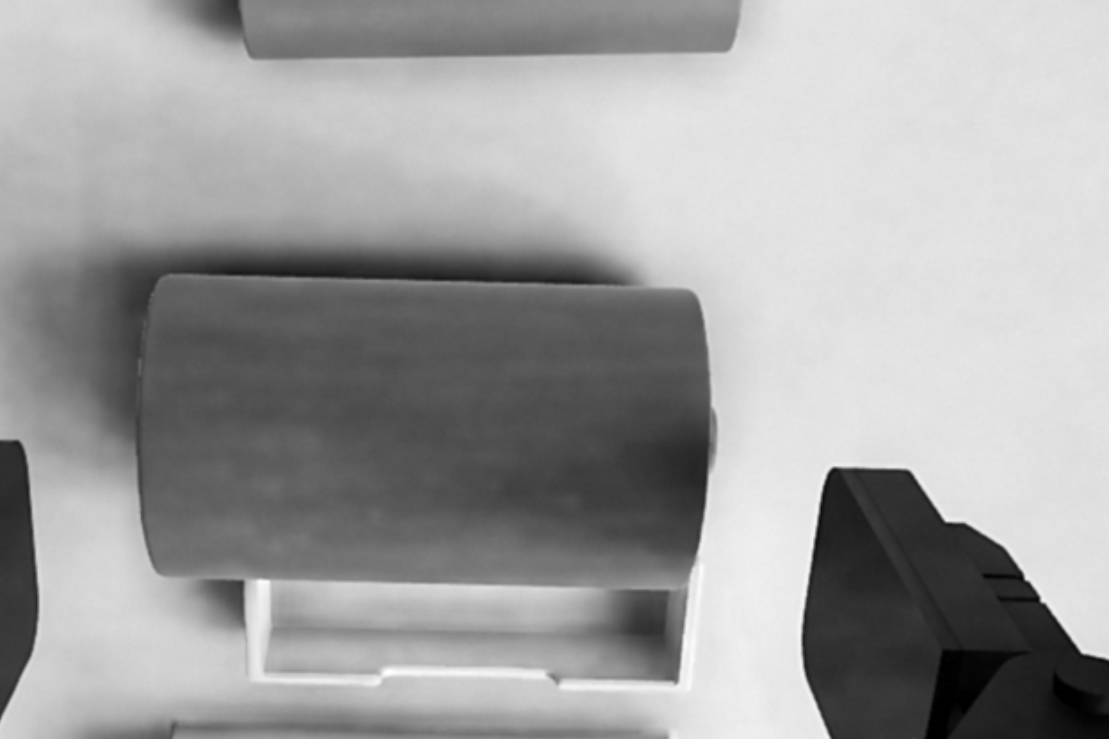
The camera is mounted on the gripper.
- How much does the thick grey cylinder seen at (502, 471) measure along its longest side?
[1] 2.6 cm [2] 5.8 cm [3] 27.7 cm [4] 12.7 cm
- 2
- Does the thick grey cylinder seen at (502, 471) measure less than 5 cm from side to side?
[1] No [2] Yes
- 2
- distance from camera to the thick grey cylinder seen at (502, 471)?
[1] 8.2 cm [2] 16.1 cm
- 2
